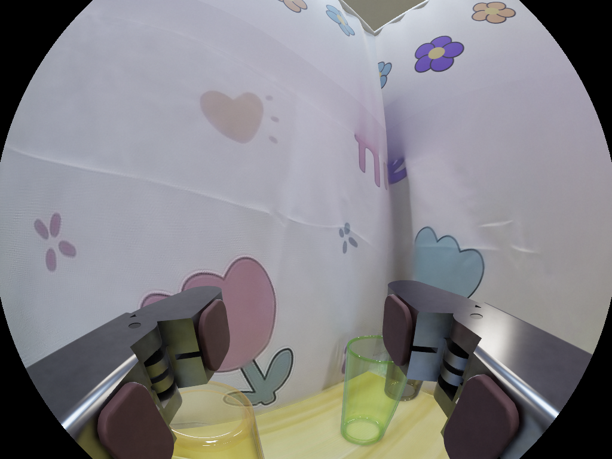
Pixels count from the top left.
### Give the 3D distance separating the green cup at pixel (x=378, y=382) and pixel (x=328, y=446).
Around 12.0cm.

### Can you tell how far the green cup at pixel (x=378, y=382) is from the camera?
It's roughly 17.0cm from the lens.

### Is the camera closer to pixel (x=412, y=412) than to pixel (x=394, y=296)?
No.

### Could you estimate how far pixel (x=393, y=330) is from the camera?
Maybe 8.6cm.

